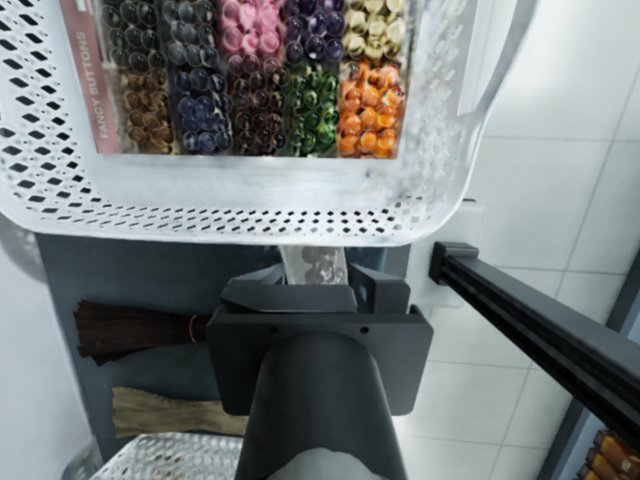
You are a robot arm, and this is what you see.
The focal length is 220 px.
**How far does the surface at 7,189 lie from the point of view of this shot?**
16.0 centimeters

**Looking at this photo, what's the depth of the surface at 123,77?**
18.2 centimeters

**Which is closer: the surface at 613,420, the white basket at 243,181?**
The white basket at 243,181

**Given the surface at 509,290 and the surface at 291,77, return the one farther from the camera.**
The surface at 509,290

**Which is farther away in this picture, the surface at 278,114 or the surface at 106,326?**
The surface at 106,326

